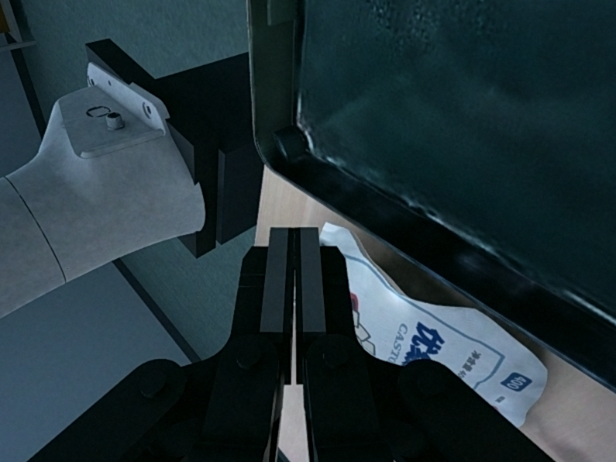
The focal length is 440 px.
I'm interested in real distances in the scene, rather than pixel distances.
Straight-line distance, the point at (x=300, y=75) to the point at (x=467, y=414): 24.6 cm.
Looking at the point at (x=452, y=154) and the point at (x=216, y=398), the one further back is the point at (x=452, y=154).
Relative to the camera, the point at (x=300, y=75) sits at a depth of 28.6 cm.
In the depth comparison of the point at (x=467, y=414) and the point at (x=373, y=201), the closer one is the point at (x=467, y=414).
The camera is separated from the point at (x=605, y=394) by 23.9 cm.
The camera is separated from the point at (x=286, y=197) by 37.2 cm.
The point at (x=605, y=394) and the point at (x=216, y=398) are 23.9 cm apart.
Straight-line distance, the point at (x=286, y=197) to the point at (x=452, y=154): 16.8 cm.
